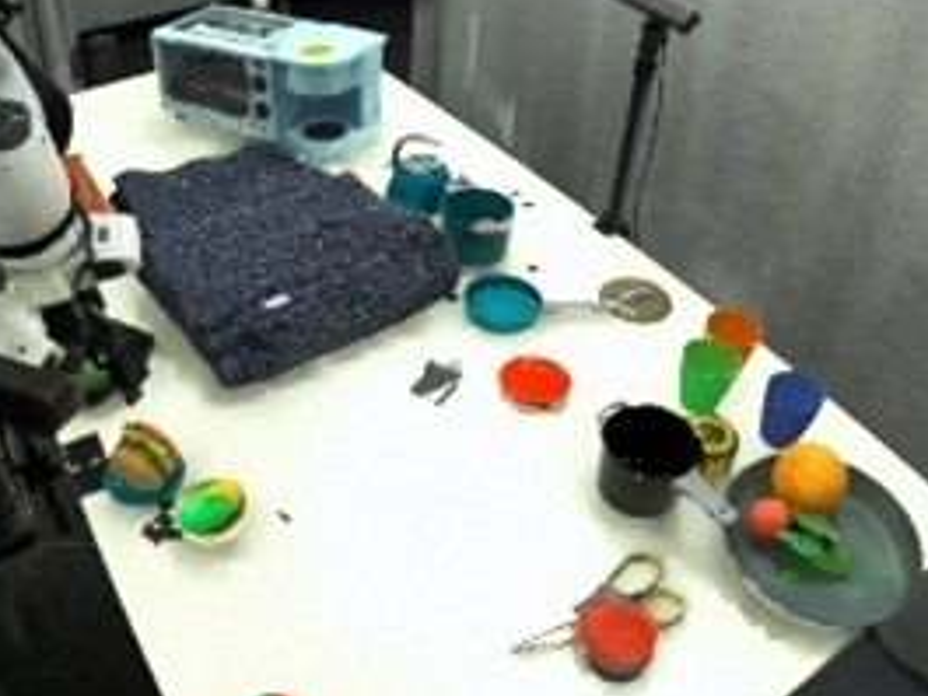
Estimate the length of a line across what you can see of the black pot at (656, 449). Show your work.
True size ~ 12.7 cm
Edges: (662, 517), (671, 409)
Apparent size = sqrt((671 - 662)**2 + (517 - 409)**2) = 108 px
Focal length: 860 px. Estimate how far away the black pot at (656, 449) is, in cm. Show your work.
Distance from the camera = focal length * true size / apparent size = 860 * 12.7 / 108 = 101.1 cm
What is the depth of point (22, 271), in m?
0.672
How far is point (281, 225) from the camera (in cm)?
123.3
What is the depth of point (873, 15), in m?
1.222
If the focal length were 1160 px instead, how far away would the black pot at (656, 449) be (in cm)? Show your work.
Distance from the camera = focal length * true size / apparent size = 1160 * 12.7 / 108 = 136.4 cm
